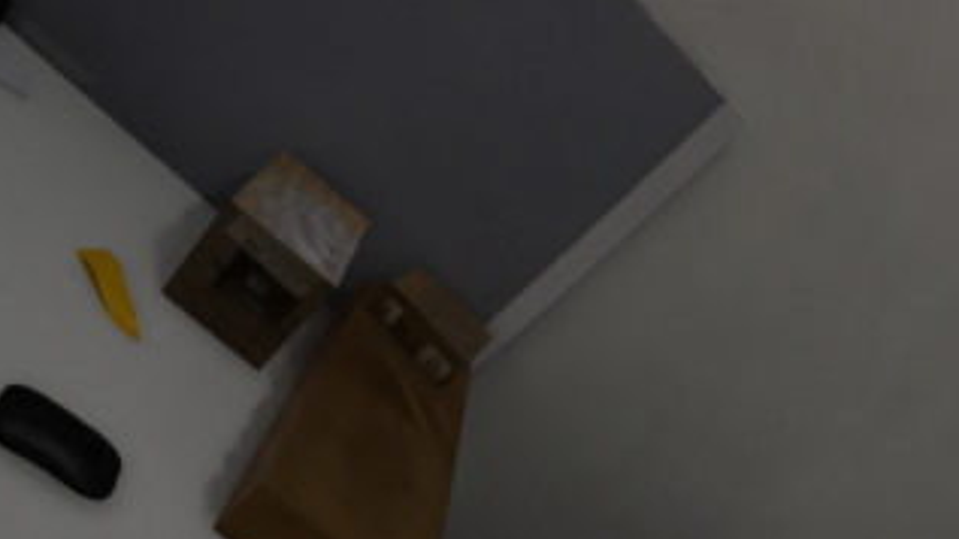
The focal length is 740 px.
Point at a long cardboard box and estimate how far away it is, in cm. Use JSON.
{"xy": [328, 519], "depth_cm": 58.4}
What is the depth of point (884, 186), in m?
0.81
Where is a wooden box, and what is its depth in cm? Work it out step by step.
Location: (255, 274)
Opposite edges: (217, 217), (322, 302)
Apparent size = √((322 − 217)² + (302 − 217)²) = 135 px
True size ≈ 13.4 cm
Distance from the camera = focal length × true size / apparent size = 740 × 13.4 / 135 = 73.5 cm
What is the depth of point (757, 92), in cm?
80.2
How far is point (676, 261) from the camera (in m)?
0.92
